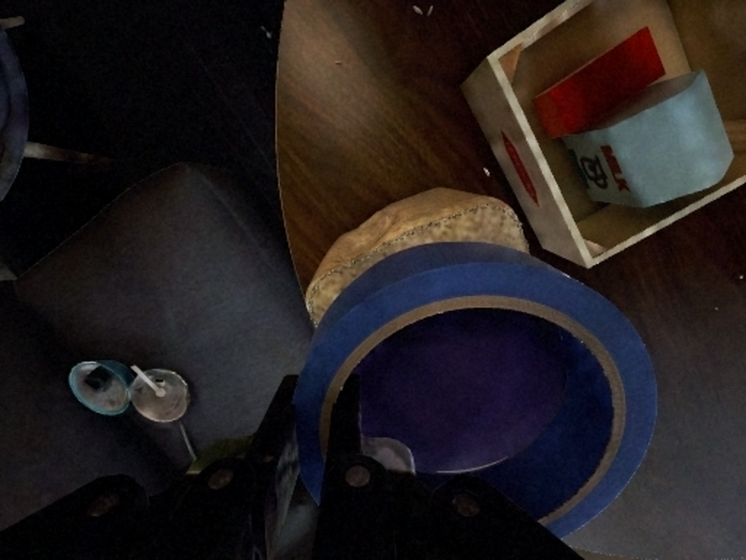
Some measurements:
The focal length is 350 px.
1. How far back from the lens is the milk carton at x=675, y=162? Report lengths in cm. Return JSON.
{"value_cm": 18.2}
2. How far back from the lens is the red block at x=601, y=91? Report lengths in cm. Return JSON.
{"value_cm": 20.7}
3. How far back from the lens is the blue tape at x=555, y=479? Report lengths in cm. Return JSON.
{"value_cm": 11.0}
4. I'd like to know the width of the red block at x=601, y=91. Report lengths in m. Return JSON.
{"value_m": 0.030}
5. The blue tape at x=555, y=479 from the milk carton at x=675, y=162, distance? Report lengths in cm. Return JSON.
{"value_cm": 17.3}
